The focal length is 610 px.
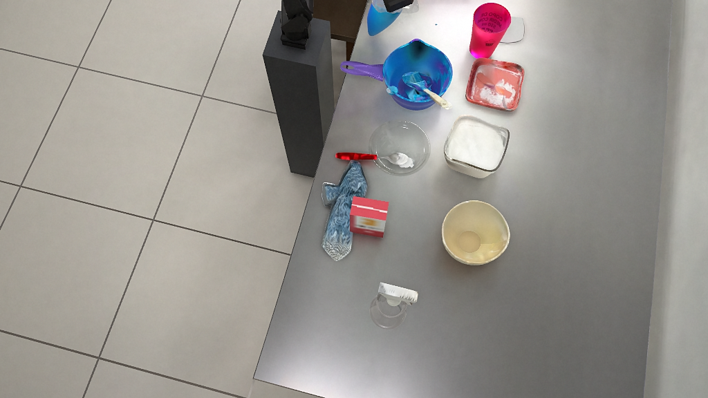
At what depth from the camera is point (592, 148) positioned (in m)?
1.447

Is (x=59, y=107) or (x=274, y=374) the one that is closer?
(x=274, y=374)

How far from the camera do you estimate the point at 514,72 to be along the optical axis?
1.514 metres

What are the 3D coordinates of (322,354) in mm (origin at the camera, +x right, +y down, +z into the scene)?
(-66, 327, 1279)

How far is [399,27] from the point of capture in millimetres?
1564

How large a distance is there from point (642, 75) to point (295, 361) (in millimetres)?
1092

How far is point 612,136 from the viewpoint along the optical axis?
145.8 centimetres

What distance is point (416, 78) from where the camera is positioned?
4.875ft

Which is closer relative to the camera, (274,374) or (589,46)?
(274,374)

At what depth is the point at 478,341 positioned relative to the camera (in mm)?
1289

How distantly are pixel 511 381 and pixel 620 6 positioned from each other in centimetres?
101.2

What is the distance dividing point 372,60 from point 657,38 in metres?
0.734

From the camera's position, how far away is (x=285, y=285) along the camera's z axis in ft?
4.362

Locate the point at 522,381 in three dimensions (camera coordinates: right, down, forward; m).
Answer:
(0.350, 0.378, 1.261)

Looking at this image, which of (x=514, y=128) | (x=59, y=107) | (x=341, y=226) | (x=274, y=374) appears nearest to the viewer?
(x=274, y=374)

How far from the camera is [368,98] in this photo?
149.2cm

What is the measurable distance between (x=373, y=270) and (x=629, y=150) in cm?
68.0

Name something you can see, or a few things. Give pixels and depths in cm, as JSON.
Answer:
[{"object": "blue patterned cloth", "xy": [337, 241], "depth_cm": 134.9}, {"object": "clear round dish", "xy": [395, 133], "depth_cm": 145.8}, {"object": "purple mixing bowl", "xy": [426, 63], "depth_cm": 149.6}, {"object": "pink plastic cup", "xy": [484, 23], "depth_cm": 149.7}, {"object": "shallow salmon pink container", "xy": [502, 89], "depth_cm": 149.6}, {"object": "beige bowl", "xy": [464, 235], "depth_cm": 136.7}]
